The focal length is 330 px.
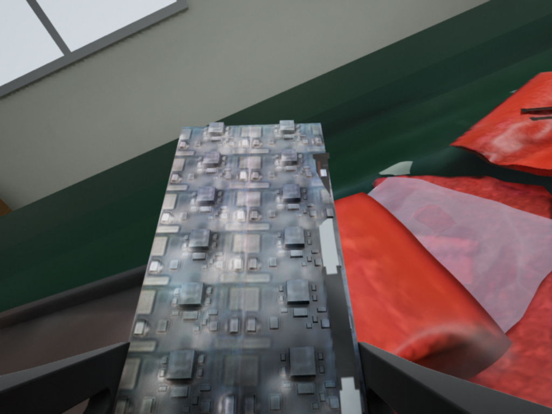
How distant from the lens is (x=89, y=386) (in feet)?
0.270

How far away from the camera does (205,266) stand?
121 mm

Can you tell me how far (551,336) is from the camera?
0.581 ft

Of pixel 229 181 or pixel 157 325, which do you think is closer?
pixel 157 325

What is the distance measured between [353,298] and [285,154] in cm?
9.5

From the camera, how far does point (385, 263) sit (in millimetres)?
210

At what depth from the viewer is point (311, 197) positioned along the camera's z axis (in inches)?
5.54

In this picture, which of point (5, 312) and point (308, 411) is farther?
point (5, 312)

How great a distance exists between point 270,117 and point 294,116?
0.068 m

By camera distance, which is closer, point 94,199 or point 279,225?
point 279,225

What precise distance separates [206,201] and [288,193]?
0.035 m

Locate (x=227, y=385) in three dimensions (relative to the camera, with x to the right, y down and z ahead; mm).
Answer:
(-14, 52, 97)

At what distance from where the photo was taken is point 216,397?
0.095 m

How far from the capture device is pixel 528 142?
28.2cm

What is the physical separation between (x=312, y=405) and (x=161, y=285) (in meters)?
0.063

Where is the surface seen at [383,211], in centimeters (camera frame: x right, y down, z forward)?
(8.5, 0.3, 26.3)

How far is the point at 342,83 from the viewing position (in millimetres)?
657
